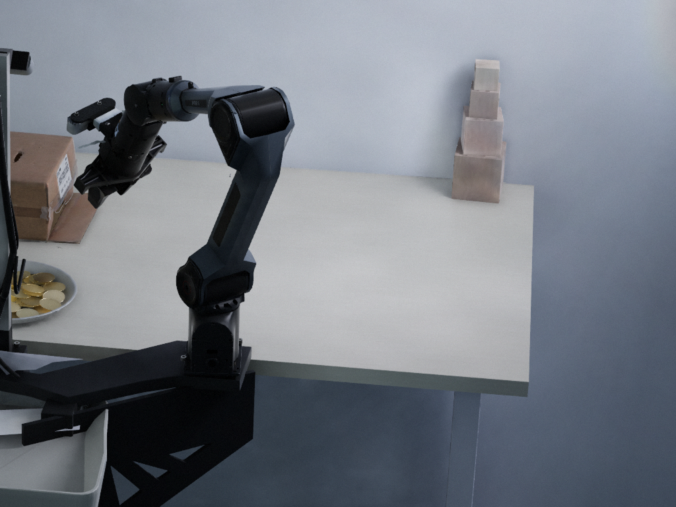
Distance, the wooden cube near (478, 170) to the light grey plate near (64, 279)? roughly 76cm
Would you say the wooden cube near (478, 170) sits under 200cm away from the camera? True or false? false
Which sits in front relative to the camera, the spot at (152, 174) or the spot at (26, 432)? the spot at (26, 432)
If you measured straight from the spot at (26, 432) to the spot at (614, 27) with a ruler, what would you get? roughly 128cm
what is distance of the spot at (234, 53) to the camera roughly 388cm
Tell me which of the spot at (391, 422) and the light grey plate near (64, 279) is more distant from the lens. the spot at (391, 422)
Give me the range from the camera to the spot at (614, 27). roughly 381cm
I want to know how far the spot at (477, 162) is from the camera. roughly 384cm
